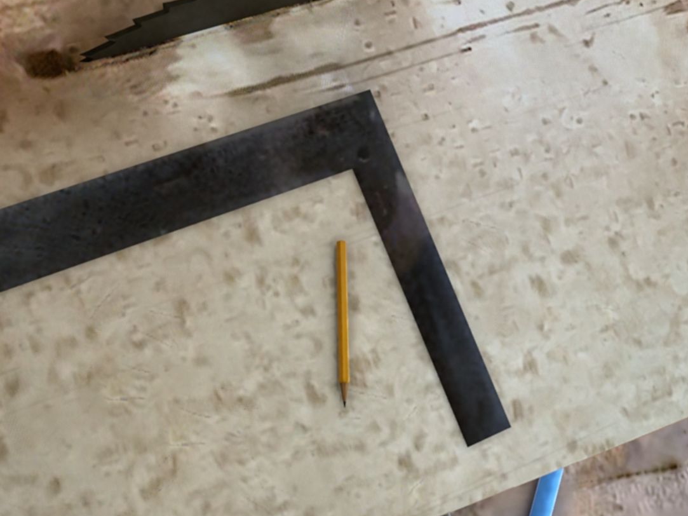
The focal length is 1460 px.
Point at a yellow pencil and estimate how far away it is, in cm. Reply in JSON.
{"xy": [344, 383], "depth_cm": 101.4}
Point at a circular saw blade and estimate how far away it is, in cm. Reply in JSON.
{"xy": [166, 26], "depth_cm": 101.8}
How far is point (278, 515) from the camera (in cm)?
97.7
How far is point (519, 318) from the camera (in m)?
1.089
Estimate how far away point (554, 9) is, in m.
1.180
